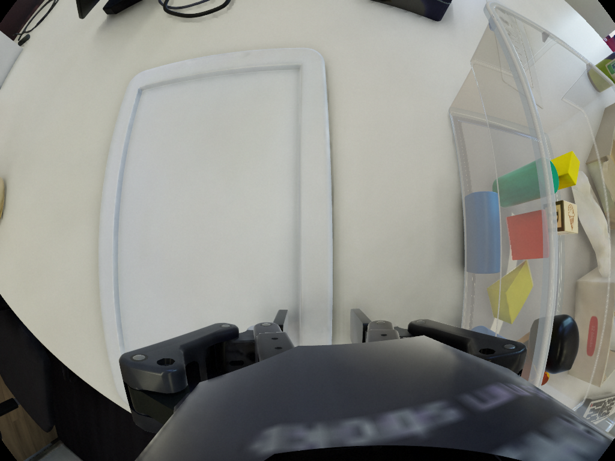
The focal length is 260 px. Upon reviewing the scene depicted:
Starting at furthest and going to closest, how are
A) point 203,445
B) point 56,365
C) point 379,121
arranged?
point 56,365, point 379,121, point 203,445

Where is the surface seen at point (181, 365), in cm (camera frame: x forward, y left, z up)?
(6.2, 3.7, -4.0)

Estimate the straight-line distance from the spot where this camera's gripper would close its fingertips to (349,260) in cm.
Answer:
5.2

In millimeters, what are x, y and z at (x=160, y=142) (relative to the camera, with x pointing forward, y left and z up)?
(185, 126, 75)

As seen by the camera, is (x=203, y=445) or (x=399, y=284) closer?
(x=203, y=445)

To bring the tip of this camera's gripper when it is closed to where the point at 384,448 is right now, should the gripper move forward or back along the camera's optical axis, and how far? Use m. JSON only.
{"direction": "back", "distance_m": 0.103}

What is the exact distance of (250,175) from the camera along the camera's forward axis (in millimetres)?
182

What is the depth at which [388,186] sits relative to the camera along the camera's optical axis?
188 mm

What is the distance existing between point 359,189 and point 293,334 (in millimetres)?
117

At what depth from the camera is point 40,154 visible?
0.640ft

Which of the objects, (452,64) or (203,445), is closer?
(203,445)

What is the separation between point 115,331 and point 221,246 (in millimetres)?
130

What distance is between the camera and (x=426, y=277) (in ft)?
0.60

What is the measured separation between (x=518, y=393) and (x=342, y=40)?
0.27 metres

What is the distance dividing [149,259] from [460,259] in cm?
25.2

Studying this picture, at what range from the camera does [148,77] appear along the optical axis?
18.5cm

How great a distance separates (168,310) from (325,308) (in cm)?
12.2

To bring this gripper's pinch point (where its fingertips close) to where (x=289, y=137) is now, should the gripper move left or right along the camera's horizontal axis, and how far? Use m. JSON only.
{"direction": "left", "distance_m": 0.021}

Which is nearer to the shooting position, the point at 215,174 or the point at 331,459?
the point at 331,459

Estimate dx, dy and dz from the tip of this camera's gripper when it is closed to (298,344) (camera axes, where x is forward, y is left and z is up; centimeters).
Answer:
(1.5, 1.4, -2.1)

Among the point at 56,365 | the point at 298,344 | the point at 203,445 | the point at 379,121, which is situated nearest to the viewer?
the point at 203,445

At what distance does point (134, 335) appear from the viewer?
172 mm

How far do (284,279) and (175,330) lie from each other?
0.10m

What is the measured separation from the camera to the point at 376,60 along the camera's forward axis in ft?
0.65

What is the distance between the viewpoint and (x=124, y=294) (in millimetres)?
175

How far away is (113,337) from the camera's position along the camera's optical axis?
0.545ft

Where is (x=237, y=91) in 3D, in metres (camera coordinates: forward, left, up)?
(0.188, 0.059, 0.117)
